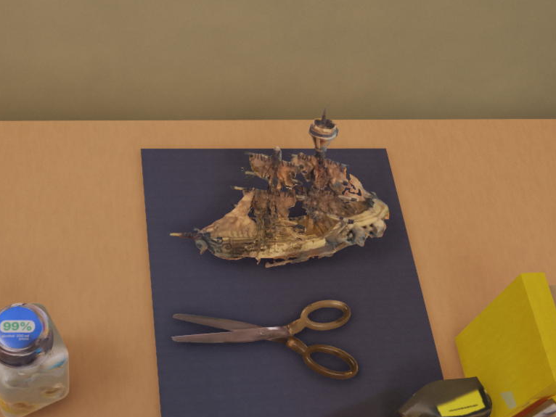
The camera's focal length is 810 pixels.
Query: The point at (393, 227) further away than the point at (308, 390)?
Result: yes
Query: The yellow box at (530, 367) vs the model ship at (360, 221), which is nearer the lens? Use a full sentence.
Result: Between the yellow box at (530, 367) and the model ship at (360, 221), the one that comes first in depth is the yellow box.
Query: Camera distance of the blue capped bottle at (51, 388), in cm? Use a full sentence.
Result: The image puts the blue capped bottle at (51, 388) at a depth of 57.9 centimetres.
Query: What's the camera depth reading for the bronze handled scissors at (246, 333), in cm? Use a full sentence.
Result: From the look of it, the bronze handled scissors at (246, 333) are 66.2 centimetres from the camera.
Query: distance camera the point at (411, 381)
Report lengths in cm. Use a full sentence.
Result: The camera is separated from the point at (411, 381) by 68.0 centimetres.
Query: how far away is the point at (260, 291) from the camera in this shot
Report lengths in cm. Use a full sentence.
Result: The depth of the point at (260, 291) is 69.4 centimetres.
